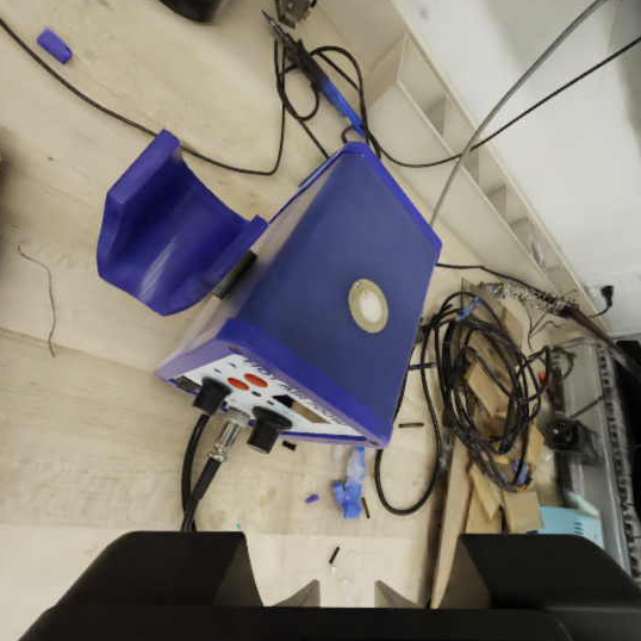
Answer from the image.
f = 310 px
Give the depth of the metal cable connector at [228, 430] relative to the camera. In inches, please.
about 8.0in
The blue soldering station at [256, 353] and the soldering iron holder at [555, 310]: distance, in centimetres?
about 52.5cm
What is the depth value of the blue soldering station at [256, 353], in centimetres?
about 11.3cm
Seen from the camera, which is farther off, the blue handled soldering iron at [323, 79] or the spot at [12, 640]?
the blue handled soldering iron at [323, 79]
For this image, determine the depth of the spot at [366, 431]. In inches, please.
about 5.4in
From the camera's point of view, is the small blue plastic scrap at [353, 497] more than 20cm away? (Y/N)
Y
